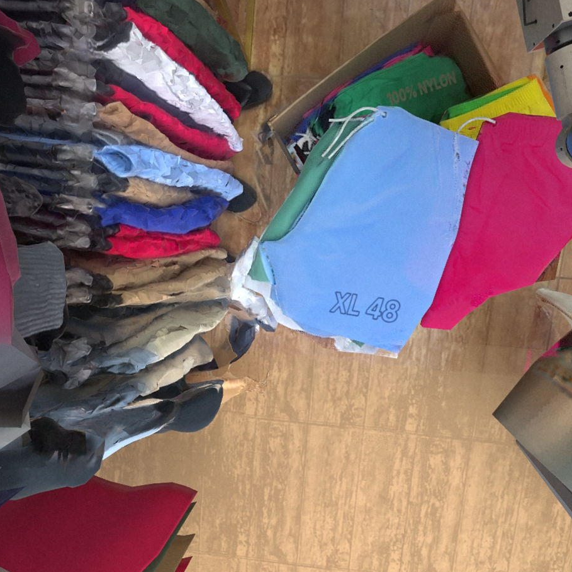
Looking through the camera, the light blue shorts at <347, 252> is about 0.84 m away.
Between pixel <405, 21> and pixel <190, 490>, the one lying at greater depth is pixel <190, 490>.
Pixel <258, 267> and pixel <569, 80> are 0.57 m apart.
